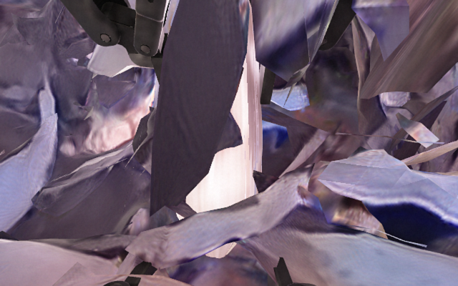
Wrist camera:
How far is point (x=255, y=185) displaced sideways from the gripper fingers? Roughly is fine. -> For point (x=255, y=185): 0.02m right.
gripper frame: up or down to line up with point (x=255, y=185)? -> The gripper should go up.
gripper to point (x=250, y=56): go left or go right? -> Right for point (x=250, y=56).
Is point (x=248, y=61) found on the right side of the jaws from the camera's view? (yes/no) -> yes
